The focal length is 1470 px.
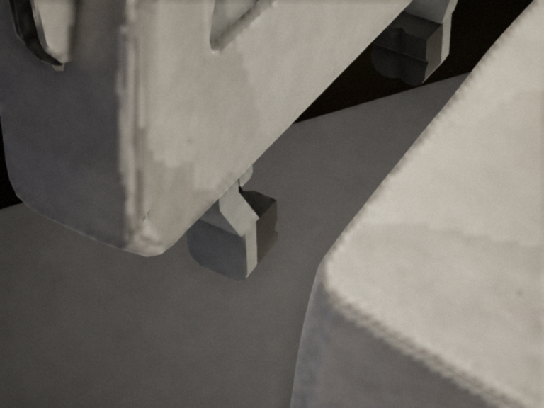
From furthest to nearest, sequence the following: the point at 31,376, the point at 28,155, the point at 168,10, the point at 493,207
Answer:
1. the point at 31,376
2. the point at 493,207
3. the point at 28,155
4. the point at 168,10

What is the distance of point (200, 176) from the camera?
301 mm

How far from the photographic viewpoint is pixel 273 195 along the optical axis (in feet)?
1.483

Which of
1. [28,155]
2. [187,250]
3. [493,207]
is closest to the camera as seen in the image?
[28,155]

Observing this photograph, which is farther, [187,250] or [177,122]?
[187,250]

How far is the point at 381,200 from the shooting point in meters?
0.343

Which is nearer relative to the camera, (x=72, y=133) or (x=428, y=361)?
(x=72, y=133)

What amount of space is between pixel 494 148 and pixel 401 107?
128mm

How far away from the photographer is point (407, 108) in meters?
0.482

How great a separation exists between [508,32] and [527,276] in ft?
0.269

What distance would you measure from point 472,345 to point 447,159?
0.171 ft

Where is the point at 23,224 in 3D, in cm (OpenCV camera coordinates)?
(-7.4, 0.6, 43.7)

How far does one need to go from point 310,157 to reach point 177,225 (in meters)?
0.168

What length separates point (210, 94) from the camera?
0.959 feet

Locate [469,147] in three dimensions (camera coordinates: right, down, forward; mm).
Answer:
(48, -14, 356)

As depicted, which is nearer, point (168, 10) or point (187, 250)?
point (168, 10)

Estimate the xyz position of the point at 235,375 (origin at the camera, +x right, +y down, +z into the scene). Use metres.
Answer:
(-0.010, 0.047, 0.405)

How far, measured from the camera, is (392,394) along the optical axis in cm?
33.5

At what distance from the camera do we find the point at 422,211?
342 millimetres

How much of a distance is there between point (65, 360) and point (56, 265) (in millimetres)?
34

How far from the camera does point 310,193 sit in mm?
454

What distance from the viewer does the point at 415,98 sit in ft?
1.594
